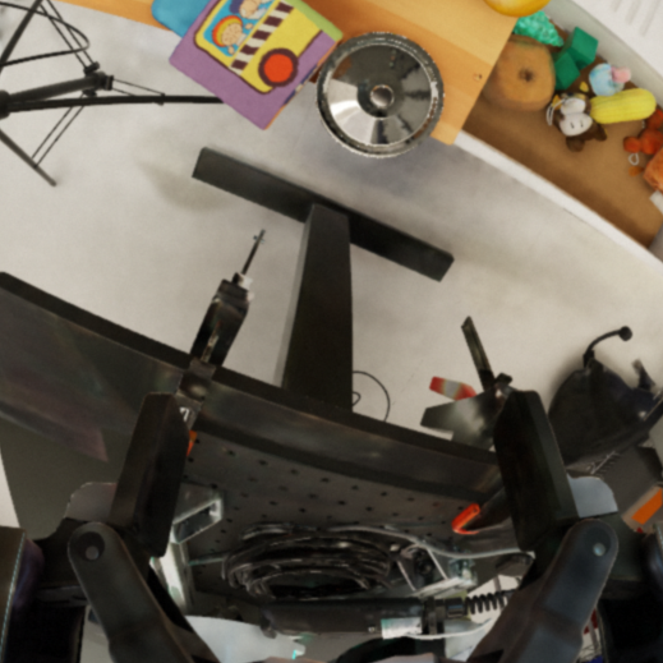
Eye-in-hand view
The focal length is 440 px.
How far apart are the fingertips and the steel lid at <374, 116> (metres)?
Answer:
0.256 metres
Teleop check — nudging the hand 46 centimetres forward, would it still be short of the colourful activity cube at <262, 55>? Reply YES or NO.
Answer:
NO
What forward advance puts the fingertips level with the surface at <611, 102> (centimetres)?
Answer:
31.9 centimetres
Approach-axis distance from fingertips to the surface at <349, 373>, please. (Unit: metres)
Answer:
0.260 metres
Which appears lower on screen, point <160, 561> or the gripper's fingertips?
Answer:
point <160, 561>
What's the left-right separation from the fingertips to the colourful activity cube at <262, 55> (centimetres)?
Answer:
left by 4.3 centimetres
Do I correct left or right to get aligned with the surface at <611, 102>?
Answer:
right
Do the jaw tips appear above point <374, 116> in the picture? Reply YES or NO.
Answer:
NO
